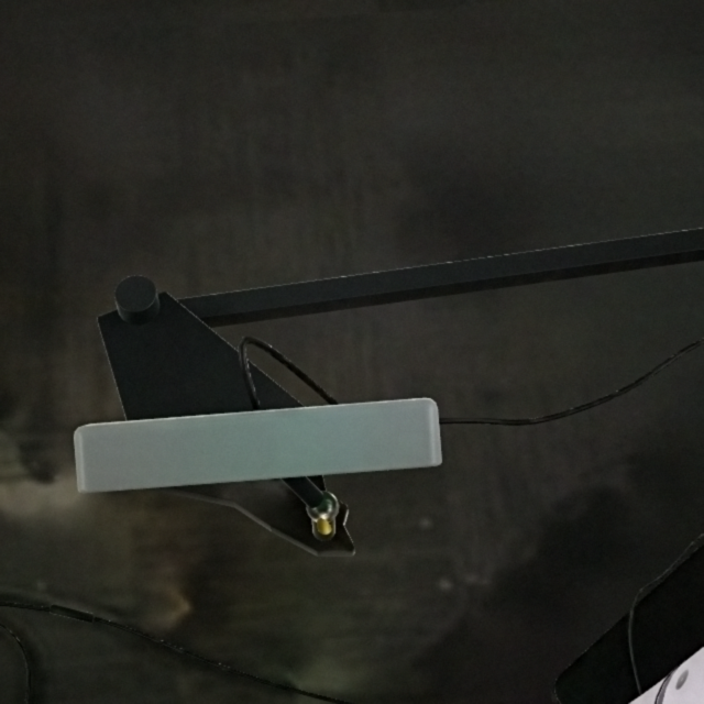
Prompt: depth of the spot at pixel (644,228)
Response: Roughly 7.2 ft.

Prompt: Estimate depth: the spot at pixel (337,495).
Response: Roughly 6.7 ft.

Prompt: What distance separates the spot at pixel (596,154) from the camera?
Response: Roughly 7.4 ft.

